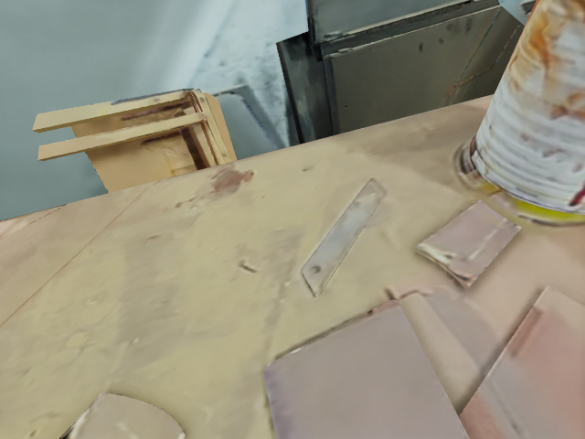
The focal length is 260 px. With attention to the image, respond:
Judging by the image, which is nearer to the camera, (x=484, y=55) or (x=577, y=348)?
(x=577, y=348)

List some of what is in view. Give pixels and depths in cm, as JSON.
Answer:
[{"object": "small mauve slab", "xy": [473, 250], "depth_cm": 16.6}, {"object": "grey blade", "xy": [320, 263], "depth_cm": 17.9}]

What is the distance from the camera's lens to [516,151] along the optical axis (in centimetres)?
18.0

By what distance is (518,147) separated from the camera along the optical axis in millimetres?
178

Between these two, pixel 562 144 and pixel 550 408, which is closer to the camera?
pixel 550 408

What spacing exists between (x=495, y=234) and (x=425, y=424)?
0.123m

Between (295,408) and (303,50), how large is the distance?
90.9 centimetres

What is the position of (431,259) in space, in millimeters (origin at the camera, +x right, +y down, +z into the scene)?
(89, 25, 169)

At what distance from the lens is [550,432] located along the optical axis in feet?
0.361

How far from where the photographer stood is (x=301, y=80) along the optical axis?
2.792 feet

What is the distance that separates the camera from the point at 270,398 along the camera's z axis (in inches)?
5.02

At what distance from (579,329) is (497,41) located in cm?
97.0

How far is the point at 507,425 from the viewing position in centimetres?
11.3

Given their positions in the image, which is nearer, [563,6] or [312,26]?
[563,6]

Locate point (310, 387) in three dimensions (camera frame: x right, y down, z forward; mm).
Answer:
(9, 81, 128)

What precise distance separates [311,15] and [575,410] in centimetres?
79.3

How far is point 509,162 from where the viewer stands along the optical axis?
187mm

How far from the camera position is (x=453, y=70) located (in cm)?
77.6
